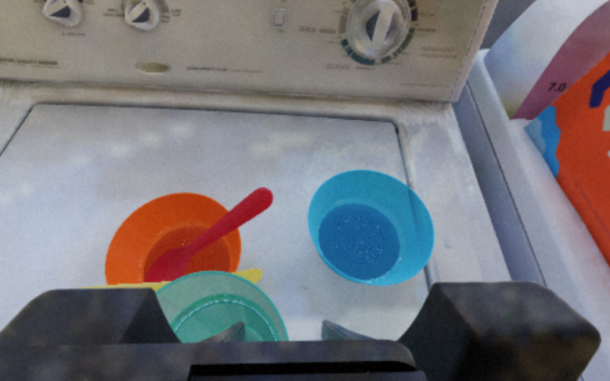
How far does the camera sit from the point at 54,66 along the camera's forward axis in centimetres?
36.3

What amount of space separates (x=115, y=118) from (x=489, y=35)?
0.776 metres

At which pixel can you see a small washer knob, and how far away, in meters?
(133,0), 0.326 meters

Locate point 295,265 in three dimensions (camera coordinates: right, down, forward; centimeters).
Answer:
(-1.3, 7.8, 31.0)

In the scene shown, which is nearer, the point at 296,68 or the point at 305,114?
the point at 296,68

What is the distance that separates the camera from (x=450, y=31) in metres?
0.372

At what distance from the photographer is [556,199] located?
380 mm

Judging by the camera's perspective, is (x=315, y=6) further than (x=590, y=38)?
No

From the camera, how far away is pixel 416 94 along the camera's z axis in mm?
414

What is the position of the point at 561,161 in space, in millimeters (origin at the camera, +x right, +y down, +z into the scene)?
(306, -36, 388)

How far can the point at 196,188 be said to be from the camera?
342 mm

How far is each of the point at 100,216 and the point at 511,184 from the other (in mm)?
519

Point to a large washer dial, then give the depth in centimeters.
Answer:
[376,13], 34.0 centimeters

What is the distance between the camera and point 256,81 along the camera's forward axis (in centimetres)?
39.1

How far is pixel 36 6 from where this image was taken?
32.4 cm

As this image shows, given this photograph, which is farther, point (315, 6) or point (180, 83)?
point (180, 83)

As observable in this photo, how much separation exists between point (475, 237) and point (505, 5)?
22.11 inches

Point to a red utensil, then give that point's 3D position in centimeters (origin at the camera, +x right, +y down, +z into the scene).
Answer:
(168,267), at (-14.0, 7.8, 28.6)

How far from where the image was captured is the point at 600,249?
1.162 ft

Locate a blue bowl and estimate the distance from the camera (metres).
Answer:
(379,242), 0.330 metres

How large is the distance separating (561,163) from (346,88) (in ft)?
0.901
